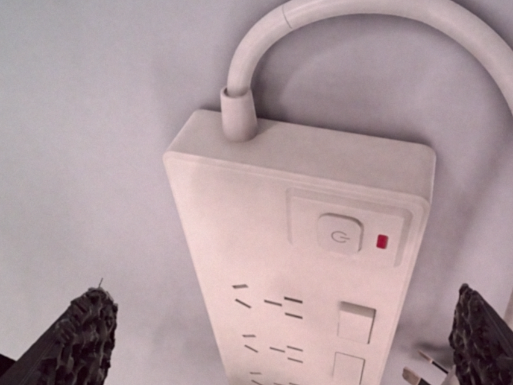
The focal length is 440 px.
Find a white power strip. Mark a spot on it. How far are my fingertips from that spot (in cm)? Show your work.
Where the fingertips would meet: pixel (281, 299), depth ≈ 11.9 cm
White power strip: pixel (327, 255), depth ≈ 15.5 cm
Ahead = object depth - fingertip depth = 15.5 - 11.9 = 3.6 cm
Right of the fingertips ≈ 1.5 cm
Down from the fingertips ≈ -0.5 cm
Total distance = √(ahead² + right² + down²) = √(3.6² + 1.5² + (-0.5)²) = 3.9 cm
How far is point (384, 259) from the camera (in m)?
0.144
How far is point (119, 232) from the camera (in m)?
0.239
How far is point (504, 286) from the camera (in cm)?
18.3
